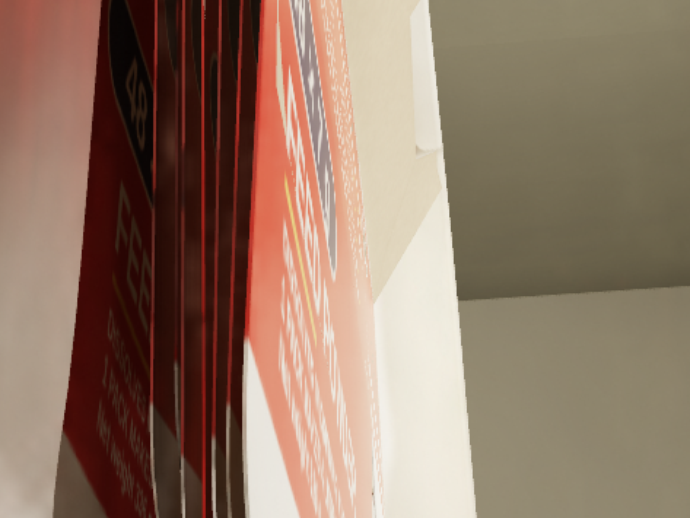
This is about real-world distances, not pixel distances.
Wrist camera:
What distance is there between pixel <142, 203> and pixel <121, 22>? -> roughly 34 mm
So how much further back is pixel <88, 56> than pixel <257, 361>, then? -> roughly 72 mm
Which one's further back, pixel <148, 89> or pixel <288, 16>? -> pixel <148, 89>
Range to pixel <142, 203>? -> roughly 237 mm
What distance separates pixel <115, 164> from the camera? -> roughly 214 mm
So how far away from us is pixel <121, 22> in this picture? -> roughly 221 mm
